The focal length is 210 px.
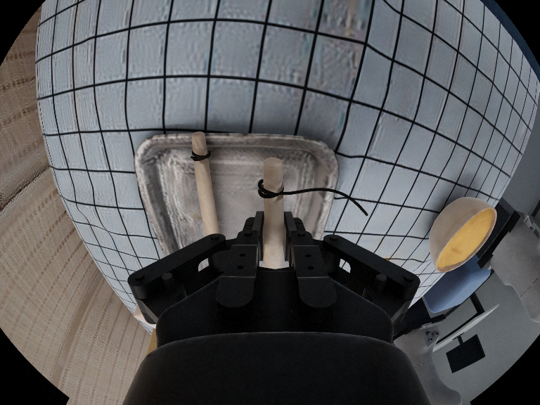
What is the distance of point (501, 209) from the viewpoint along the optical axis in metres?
0.268

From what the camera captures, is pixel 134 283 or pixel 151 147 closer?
pixel 134 283

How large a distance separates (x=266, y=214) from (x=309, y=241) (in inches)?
1.31

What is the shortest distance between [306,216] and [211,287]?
156 millimetres

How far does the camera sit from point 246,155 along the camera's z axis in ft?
0.579

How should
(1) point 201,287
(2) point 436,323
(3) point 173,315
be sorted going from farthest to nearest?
(2) point 436,323 → (1) point 201,287 → (3) point 173,315

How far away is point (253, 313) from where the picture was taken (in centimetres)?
6.1

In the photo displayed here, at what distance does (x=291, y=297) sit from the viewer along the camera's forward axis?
0.229 feet

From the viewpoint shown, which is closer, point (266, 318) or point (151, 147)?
point (266, 318)

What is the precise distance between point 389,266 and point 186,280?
0.096 metres

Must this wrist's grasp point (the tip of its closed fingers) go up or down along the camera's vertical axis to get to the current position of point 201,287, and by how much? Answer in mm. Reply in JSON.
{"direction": "down", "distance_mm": 26}

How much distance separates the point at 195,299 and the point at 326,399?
6.1 centimetres

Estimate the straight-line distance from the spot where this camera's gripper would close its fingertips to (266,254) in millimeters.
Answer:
23

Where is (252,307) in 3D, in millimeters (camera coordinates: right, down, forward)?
(-5, 33, 60)

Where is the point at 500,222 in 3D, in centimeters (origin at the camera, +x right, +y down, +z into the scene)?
(54.0, 4.7, 26.7)

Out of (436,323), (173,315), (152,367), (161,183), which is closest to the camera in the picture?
(152,367)

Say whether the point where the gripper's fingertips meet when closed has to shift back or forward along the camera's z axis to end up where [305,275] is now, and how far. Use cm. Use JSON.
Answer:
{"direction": "back", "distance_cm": 8.2}

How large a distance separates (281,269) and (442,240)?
8.58 inches

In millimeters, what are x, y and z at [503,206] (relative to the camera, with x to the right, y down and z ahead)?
(557, 9, 270)

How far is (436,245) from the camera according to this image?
19.1 cm

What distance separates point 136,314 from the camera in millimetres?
266

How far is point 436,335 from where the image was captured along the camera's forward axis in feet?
1.555

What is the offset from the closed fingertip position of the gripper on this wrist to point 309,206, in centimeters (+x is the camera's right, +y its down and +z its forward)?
(3.7, -1.4, 5.3)

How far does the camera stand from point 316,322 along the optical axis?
5.6 cm

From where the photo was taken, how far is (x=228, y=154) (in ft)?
0.576

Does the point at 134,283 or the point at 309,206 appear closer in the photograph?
the point at 134,283
